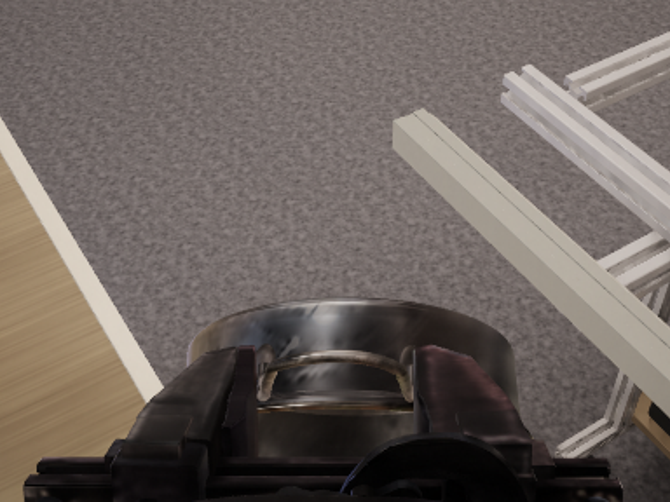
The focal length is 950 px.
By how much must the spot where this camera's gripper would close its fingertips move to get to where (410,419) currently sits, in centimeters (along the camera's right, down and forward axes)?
(2.3, 2.2, 9.0)

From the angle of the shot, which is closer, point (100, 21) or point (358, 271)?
point (358, 271)

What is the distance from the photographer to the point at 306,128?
1440mm

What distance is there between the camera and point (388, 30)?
1616mm

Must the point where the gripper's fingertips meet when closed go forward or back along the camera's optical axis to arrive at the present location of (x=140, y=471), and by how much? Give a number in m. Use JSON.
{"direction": "back", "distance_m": 0.051}

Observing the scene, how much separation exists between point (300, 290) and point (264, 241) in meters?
0.102

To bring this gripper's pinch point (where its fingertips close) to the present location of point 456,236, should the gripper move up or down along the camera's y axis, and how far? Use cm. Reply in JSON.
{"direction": "up", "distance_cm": 5.1}

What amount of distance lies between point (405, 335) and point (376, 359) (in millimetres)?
29

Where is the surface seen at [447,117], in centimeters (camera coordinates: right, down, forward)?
(17.3, -20.5, 145.1)

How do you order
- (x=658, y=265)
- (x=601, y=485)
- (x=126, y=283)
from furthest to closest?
(x=126, y=283) → (x=658, y=265) → (x=601, y=485)

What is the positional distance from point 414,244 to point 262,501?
1135 millimetres

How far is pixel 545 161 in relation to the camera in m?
1.378

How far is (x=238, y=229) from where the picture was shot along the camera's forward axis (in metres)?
1.294

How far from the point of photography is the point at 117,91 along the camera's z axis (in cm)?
151.2

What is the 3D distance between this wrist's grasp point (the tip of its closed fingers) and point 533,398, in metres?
0.931

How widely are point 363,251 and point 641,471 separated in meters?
0.448

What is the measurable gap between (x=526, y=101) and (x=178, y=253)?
2.640 feet

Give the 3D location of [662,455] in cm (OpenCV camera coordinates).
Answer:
(36.2, 22.7, 103.7)

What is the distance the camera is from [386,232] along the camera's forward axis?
4.212 feet

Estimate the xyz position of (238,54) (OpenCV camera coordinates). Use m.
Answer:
(-0.160, -0.325, 1.575)

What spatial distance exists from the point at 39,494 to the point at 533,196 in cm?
122.1

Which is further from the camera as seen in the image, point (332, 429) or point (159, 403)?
point (332, 429)

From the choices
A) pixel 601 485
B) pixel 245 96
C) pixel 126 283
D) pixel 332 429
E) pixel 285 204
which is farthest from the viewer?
pixel 245 96

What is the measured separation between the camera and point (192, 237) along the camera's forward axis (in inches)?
50.58

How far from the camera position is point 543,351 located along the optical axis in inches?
44.88

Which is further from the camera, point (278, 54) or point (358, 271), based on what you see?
point (278, 54)

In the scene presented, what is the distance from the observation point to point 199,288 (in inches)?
48.11
